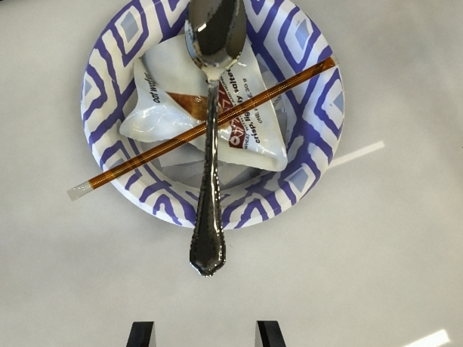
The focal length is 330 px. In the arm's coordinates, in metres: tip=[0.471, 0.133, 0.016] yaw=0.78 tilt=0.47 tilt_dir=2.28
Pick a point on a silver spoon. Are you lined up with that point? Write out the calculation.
Silver spoon: pixel (211, 26)
Spot straight below the gripper: (201, 298)
Error right in the picture ≈ 0.005 m
Error up in the picture ≈ 0.163 m
Picture right, in the arm's axes = (cos(yaw), sin(yaw)) = (cos(0.78), sin(0.78)) = (0.711, 0.703)
Picture up, in the arm's axes = (-sin(yaw), cos(yaw)) = (-0.703, 0.711)
Move = error right × picture right + error up × picture up = 0.005 × (0.711, 0.703) + 0.163 × (-0.703, 0.711) = (-0.111, 0.119) m
New position = tip + move = (0.471, 0.133) + (-0.111, 0.119) = (0.360, 0.252) m
Length of the move = √((-0.111)² + 0.119²) = 0.163 m
Lined up (within 0.02 m)? 0.163 ≥ 0.02, so no
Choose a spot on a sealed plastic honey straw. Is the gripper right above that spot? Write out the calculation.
Sealed plastic honey straw: pixel (101, 179)
Spot straight below the gripper: (201, 298)
Error right in the picture ≈ -0.053 m
Error up in the picture ≈ 0.068 m
Picture right, in the arm's axes = (cos(yaw), sin(yaw)) = (cos(0.78), sin(0.78)) = (0.711, 0.703)
Picture up, in the arm's axes = (-sin(yaw), cos(yaw)) = (-0.703, 0.711)
Move = error right × picture right + error up × picture up = -0.053 × (0.711, 0.703) + 0.068 × (-0.703, 0.711) = (-0.085, 0.011) m
New position = tip + move = (0.471, 0.133) + (-0.085, 0.011) = (0.386, 0.144) m
Length of the move = √((-0.085)² + 0.011²) = 0.086 m
Lined up (within 0.02 m)? 0.086 ≥ 0.02, so no
